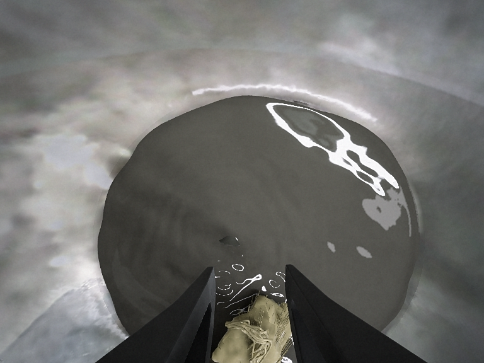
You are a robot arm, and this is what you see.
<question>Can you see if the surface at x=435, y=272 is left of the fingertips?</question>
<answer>Nope</answer>
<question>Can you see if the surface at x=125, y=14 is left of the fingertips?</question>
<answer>Yep</answer>
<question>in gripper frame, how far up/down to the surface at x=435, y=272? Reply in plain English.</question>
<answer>The gripper should go 2.0 cm down.</answer>
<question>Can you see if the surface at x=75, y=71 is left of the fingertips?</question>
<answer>Yep</answer>
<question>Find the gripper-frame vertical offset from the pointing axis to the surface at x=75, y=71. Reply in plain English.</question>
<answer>It's 8.7 cm up.</answer>
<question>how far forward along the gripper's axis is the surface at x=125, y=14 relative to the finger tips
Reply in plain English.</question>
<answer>1.2 cm more.</answer>
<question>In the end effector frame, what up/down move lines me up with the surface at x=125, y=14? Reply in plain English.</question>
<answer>That's 10.6 cm up, gripper frame.</answer>
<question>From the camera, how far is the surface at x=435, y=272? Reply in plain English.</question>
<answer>Its depth is about 14.1 cm.</answer>
